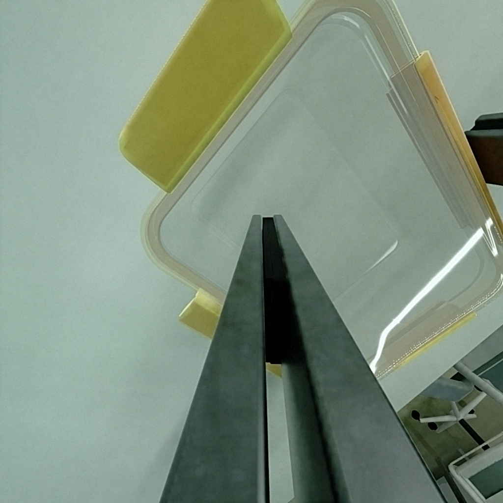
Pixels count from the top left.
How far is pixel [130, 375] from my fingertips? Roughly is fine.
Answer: 24 cm
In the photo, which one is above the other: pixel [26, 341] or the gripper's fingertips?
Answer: The gripper's fingertips
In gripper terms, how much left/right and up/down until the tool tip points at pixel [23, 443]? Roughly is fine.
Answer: Left 29 cm, down 28 cm
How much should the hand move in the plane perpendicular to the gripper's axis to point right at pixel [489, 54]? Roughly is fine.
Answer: Right 16 cm, up 10 cm
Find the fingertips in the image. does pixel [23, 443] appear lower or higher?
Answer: Lower
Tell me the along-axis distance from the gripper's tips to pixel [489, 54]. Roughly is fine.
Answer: 10 cm
